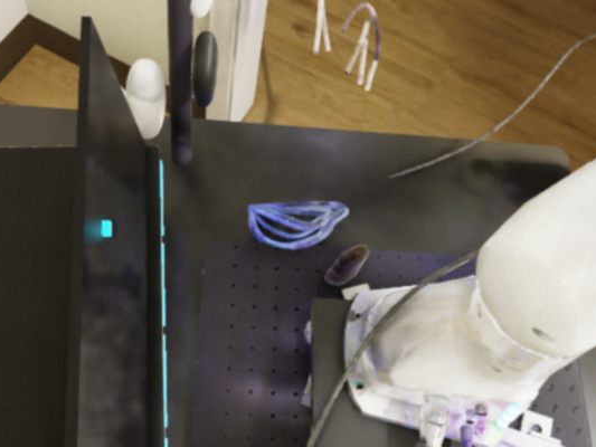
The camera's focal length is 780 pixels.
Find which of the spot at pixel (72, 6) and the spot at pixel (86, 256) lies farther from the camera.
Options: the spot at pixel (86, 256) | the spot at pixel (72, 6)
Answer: the spot at pixel (72, 6)
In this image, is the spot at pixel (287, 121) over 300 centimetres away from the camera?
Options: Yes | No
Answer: No
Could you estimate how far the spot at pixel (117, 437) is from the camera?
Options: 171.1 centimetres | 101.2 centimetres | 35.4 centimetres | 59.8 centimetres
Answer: 59.8 centimetres
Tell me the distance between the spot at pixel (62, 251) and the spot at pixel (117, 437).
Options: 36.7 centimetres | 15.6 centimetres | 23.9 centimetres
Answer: 23.9 centimetres
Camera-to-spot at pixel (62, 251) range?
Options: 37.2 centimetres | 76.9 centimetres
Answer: 76.9 centimetres
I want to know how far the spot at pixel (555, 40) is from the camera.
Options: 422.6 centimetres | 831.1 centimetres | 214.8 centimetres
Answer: 214.8 centimetres
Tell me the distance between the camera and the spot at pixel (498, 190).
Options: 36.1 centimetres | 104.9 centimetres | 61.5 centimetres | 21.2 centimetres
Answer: 104.9 centimetres
